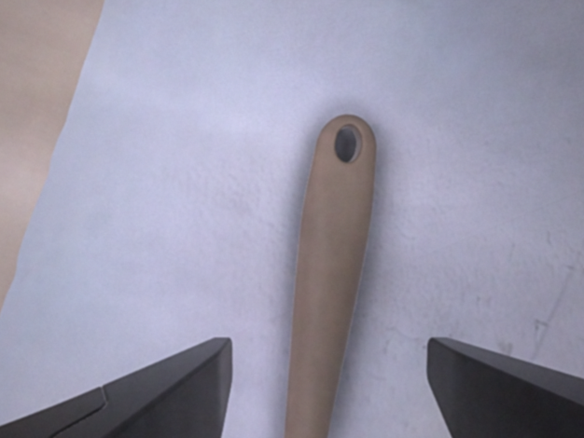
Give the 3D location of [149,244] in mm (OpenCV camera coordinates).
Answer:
(-54, 10, 135)

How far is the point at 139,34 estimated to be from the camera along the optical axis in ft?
0.43

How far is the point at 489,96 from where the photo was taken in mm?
130

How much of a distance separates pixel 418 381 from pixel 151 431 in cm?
12.1

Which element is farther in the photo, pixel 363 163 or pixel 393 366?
pixel 393 366

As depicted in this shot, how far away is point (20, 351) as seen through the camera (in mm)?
139

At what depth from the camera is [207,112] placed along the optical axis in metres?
0.13

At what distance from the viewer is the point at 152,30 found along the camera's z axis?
0.13m

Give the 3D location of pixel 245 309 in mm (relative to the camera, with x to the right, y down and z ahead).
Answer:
(-18, 35, 136)

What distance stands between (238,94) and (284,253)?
0.201 feet

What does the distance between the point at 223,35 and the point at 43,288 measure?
117mm

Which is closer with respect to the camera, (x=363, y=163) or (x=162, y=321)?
(x=363, y=163)

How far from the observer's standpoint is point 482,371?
6.1cm

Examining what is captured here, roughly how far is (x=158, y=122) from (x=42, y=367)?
0.10 meters

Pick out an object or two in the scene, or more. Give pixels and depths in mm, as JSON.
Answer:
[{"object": "brown-handled ladle", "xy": [312, 372], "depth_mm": 119}]

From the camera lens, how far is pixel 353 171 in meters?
0.12

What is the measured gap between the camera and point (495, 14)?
12.8cm
